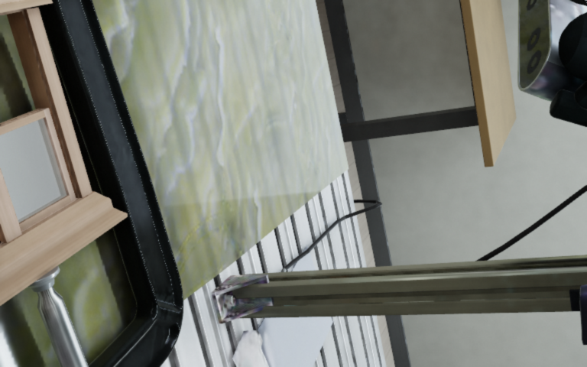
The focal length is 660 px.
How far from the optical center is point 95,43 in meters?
0.431

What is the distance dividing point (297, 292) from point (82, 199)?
0.212 meters

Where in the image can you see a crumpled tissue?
(252, 351)

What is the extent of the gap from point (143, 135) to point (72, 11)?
11.0 centimetres

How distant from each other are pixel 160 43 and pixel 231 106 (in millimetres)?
109

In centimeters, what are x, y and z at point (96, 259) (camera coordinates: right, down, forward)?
(-13.1, 5.0, 43.6)

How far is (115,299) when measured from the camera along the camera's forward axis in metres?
0.449

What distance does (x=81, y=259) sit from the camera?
1.391 feet

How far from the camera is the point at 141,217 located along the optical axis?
45.8cm

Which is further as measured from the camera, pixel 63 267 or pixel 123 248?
pixel 123 248

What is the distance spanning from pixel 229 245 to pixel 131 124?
0.174 m

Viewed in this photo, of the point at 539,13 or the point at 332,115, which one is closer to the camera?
the point at 539,13

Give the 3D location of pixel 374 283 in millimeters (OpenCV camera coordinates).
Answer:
(63, 78, 515)

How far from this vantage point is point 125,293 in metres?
0.459

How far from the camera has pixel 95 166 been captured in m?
0.430

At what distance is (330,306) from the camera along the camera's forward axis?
0.539 m

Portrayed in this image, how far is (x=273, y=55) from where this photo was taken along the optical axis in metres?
0.697

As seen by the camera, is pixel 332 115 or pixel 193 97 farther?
pixel 332 115
